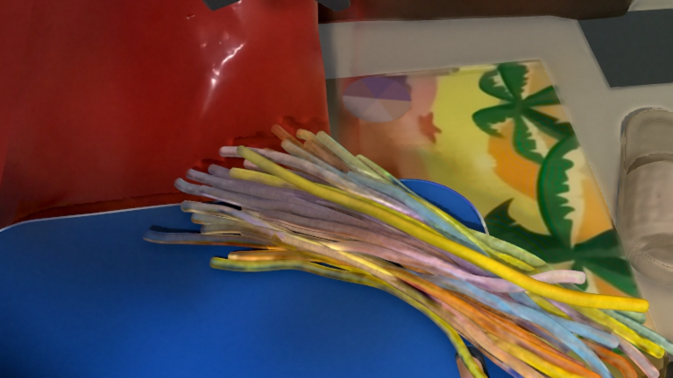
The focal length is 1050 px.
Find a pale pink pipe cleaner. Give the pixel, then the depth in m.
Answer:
(351, 246), 0.736 m

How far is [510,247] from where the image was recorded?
2.374 ft

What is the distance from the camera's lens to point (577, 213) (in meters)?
1.13

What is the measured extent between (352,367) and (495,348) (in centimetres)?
9.6

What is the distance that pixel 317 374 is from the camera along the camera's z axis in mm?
696

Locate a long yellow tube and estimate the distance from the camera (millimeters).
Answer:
(448, 330), 709 millimeters

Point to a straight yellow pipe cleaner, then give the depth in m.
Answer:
(357, 206), 0.732 m

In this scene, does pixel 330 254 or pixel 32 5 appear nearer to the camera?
pixel 330 254

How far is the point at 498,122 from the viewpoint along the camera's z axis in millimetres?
1221

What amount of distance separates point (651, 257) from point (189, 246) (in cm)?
52.2

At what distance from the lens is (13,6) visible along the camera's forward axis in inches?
35.54

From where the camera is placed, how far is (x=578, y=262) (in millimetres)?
1079

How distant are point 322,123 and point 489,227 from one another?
0.800 feet

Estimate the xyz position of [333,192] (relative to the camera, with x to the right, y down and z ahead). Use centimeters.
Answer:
(-0.2, 0.2, 74.5)

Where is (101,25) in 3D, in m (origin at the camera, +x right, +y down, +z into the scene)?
(-0.204, -0.142, 0.909)

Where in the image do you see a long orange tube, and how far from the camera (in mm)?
(504, 336), 678 mm

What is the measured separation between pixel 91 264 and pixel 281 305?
14.6cm

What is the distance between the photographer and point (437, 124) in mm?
1216

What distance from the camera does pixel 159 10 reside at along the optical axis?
92.2cm

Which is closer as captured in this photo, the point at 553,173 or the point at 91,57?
the point at 91,57

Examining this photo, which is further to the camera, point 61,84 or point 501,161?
point 501,161
